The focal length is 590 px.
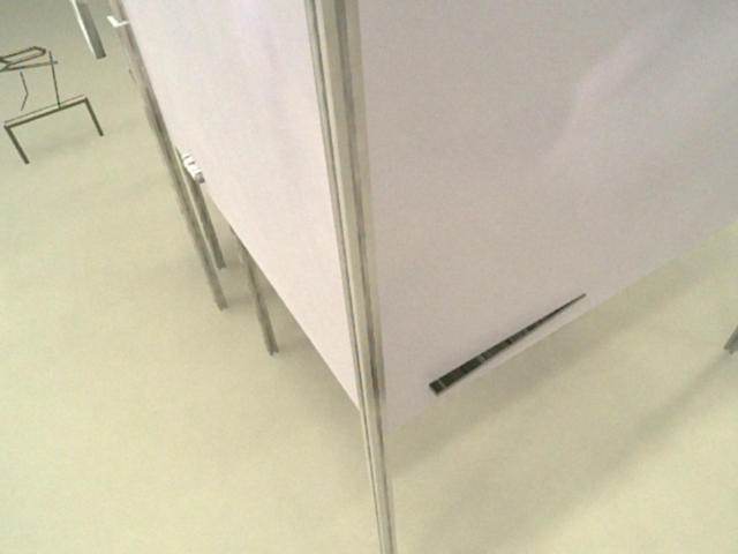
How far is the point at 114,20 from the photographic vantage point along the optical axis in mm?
1363

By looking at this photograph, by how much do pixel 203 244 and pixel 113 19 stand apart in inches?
27.20

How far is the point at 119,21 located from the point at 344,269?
1.061m

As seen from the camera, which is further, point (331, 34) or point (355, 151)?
point (355, 151)

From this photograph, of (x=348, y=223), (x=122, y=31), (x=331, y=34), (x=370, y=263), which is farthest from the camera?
(x=122, y=31)

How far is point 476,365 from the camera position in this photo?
3.133 ft

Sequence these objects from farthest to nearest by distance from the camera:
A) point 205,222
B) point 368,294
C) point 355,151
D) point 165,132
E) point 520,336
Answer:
point 205,222 → point 165,132 → point 520,336 → point 368,294 → point 355,151

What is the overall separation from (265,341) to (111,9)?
999 millimetres

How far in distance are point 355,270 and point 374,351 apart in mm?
162

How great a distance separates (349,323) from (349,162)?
241 millimetres

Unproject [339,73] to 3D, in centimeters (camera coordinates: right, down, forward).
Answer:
(-2.2, -15.5, 45.3)

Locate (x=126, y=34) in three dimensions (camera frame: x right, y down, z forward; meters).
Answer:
(-0.558, -0.558, 1.367)

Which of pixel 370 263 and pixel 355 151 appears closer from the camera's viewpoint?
pixel 355 151

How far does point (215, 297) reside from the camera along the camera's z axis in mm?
2021

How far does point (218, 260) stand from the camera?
85.50 inches

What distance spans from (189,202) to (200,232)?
0.386 ft

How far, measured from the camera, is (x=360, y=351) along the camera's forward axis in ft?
2.337

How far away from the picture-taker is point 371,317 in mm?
687

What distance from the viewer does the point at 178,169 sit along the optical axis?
1.643m

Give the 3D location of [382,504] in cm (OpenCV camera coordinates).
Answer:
(2.3, 40.1, 104.8)

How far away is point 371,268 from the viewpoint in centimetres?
62.1

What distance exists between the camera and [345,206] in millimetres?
544

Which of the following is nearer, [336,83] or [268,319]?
[336,83]
